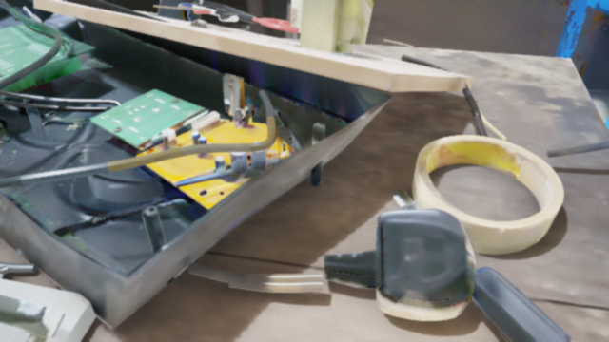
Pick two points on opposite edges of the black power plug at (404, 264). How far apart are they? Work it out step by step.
Physical size ≈ 6.1 cm
Opposite edges: (380, 308), (436, 209)
Size in the image = √((436 - 380)² + (308 - 209)²) = 114 px
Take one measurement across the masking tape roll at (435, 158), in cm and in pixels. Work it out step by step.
Physical size ≈ 8.8 cm
Opposite edges: (433, 141), (544, 235)
Size in the image = √((544 - 433)² + (235 - 141)²) = 145 px
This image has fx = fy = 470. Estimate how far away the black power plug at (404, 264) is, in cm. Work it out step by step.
Distance from the camera = focal length · physical size / size in the image = 470 · 6.1 / 114 = 25.1 cm
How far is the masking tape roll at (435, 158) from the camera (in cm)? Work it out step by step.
Distance from the camera = focal length · physical size / size in the image = 470 · 8.8 / 145 = 28.5 cm
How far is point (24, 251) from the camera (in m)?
0.255
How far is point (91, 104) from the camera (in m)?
0.387
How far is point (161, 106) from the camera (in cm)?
31.2
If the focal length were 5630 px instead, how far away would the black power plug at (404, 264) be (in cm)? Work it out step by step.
Distance from the camera = focal length · physical size / size in the image = 5630 · 6.1 / 114 = 301.3 cm
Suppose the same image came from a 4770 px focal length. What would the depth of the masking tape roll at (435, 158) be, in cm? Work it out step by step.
Distance from the camera = focal length · physical size / size in the image = 4770 · 8.8 / 145 = 289.5 cm
